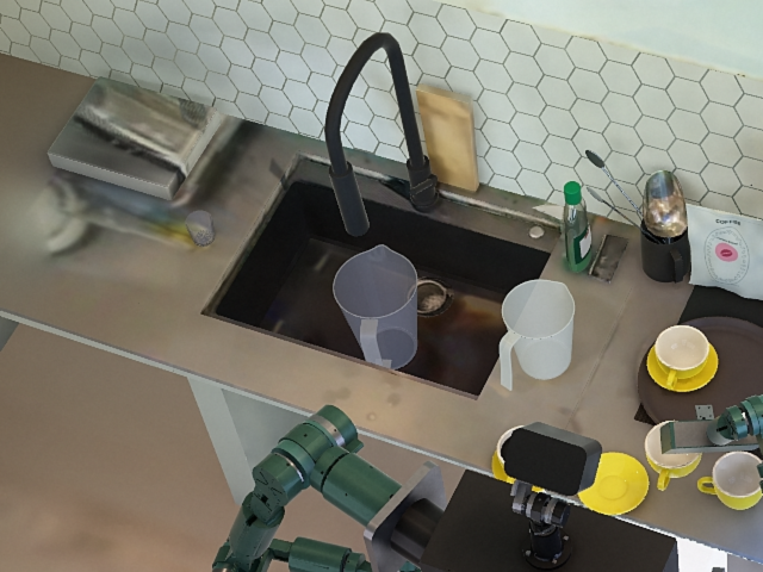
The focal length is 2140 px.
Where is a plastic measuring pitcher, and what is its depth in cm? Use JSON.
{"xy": [388, 324], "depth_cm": 401.7}
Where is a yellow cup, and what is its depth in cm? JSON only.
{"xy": [682, 343], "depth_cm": 383.4}
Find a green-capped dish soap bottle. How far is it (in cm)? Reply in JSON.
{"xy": [574, 249], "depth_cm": 394.1}
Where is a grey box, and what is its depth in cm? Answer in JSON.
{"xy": [168, 130], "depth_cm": 430.2}
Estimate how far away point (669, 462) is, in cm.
357.4
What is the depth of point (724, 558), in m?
4.015
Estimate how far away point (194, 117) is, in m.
4.313
